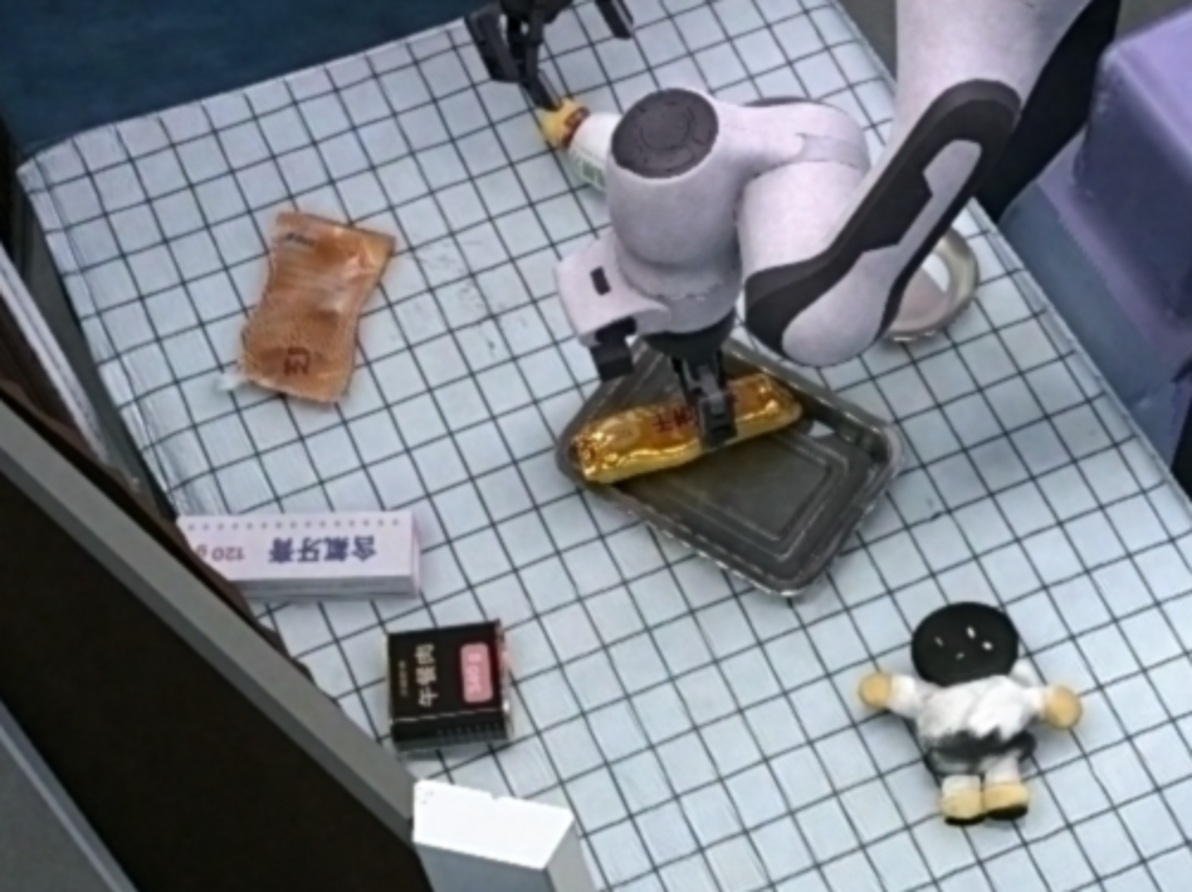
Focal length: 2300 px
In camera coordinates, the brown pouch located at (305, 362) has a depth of 1.87 m.
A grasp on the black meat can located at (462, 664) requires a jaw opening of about 0.09 m.
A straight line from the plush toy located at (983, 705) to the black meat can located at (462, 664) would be 0.39 m long.
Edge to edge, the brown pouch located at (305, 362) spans 0.09 m.
